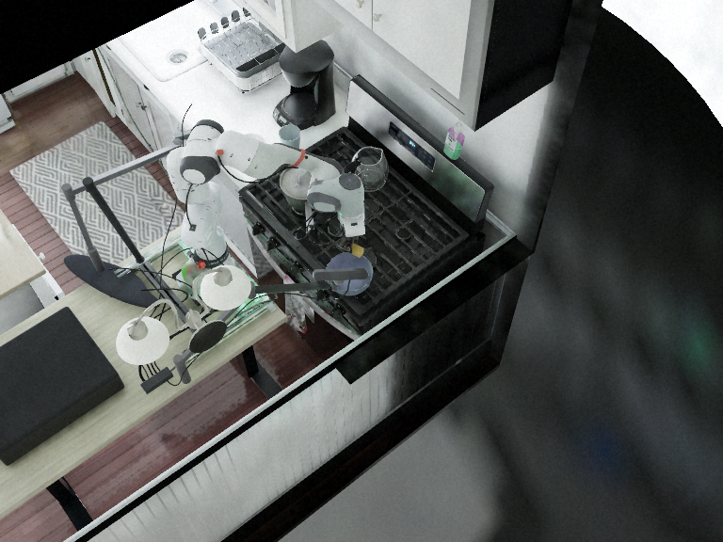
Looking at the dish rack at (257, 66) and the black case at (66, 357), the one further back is the dish rack.
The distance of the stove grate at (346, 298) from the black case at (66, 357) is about 1.0 m.
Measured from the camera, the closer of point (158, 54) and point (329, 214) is point (329, 214).
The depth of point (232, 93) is 3.6 m.
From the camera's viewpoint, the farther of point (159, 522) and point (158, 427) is point (158, 427).
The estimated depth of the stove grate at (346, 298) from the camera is 2.9 m.
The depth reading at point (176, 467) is 2.6 m.
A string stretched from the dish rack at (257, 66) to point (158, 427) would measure 1.6 m.
